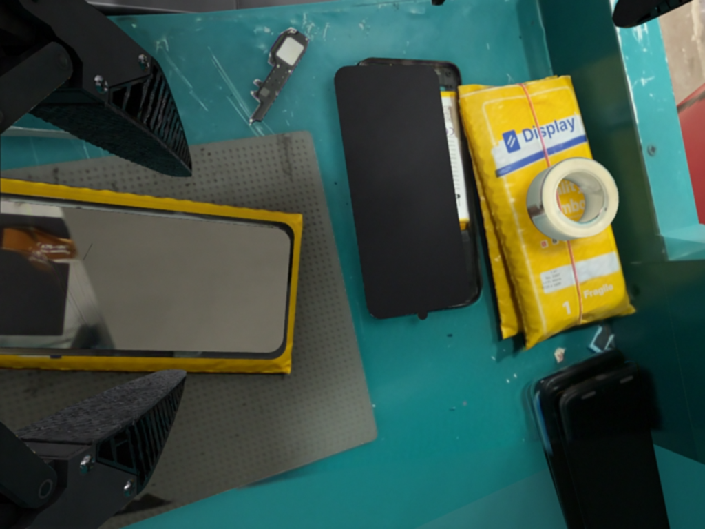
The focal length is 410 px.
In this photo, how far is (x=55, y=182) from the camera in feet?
0.696

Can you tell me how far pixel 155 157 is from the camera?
0.155 metres

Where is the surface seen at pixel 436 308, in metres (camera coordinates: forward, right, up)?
(0.261, 0.054, -0.029)

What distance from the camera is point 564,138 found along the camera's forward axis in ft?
0.882

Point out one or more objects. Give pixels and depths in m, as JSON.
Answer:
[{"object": "phone screen", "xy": [76, 266], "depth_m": 0.200}, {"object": "white tape roll", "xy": [584, 175], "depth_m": 0.250}, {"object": "open black phone", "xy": [442, 69], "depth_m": 0.271}]

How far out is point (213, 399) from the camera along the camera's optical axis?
0.750ft

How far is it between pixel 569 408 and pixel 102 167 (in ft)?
1.041

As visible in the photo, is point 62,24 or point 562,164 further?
point 562,164

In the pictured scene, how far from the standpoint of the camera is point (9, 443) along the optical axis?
85 mm

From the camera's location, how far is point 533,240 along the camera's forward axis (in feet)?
0.852

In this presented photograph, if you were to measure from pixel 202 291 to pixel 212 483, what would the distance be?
0.109 meters

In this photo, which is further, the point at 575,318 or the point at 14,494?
the point at 575,318

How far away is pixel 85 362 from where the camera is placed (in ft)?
0.682

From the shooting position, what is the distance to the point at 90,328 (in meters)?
0.201

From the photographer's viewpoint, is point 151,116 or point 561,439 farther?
point 561,439

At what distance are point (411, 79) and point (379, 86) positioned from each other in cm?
2.3

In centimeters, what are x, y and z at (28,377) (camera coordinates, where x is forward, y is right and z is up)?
(20.6, -16.5, -5.8)

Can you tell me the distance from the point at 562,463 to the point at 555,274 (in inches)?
5.08
